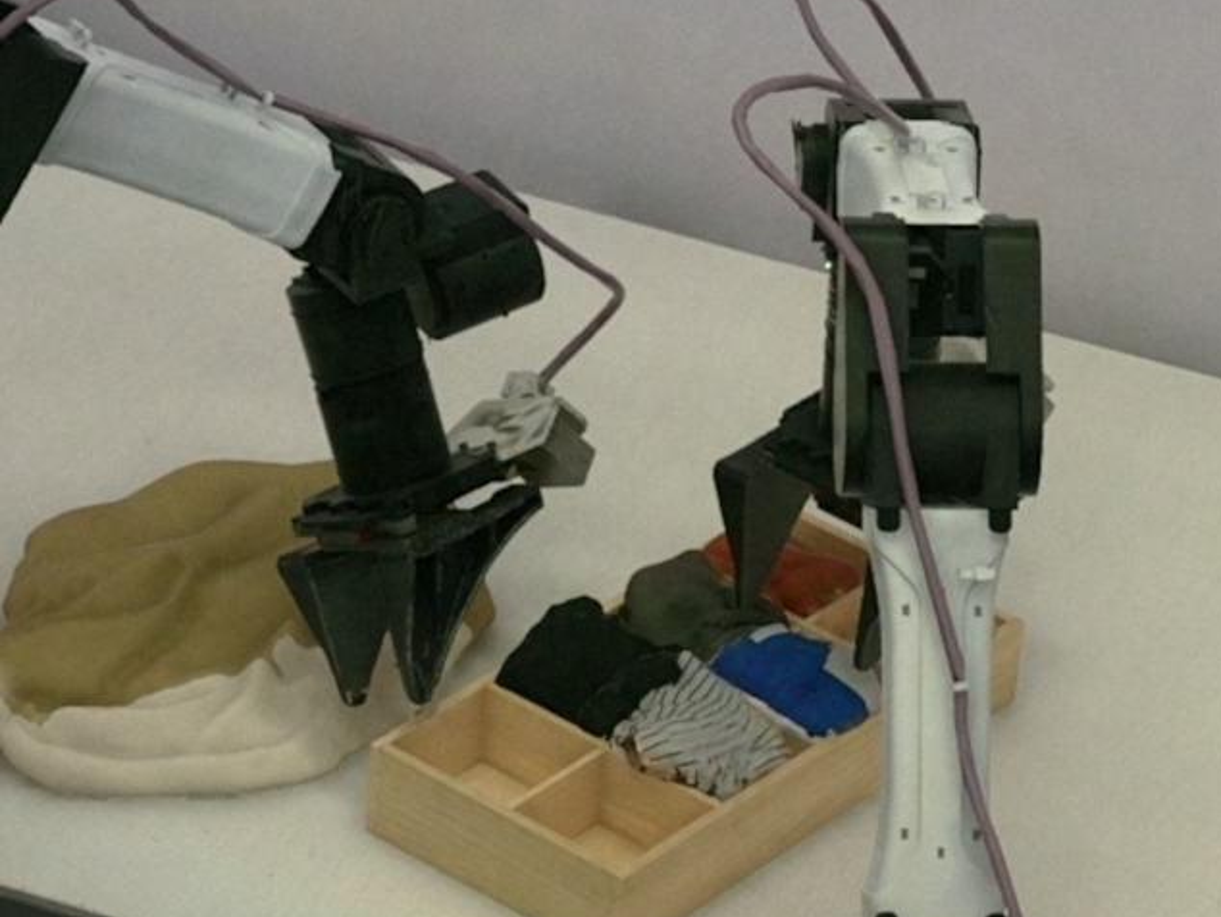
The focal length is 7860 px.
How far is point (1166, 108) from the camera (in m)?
4.233
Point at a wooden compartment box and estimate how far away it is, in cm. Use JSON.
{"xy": [467, 769], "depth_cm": 390.1}
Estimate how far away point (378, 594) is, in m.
3.865
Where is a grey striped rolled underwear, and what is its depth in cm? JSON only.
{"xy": [715, 736], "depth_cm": 383.3}
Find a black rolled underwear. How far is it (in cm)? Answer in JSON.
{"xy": [623, 671], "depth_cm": 386.5}
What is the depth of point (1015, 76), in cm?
425.9
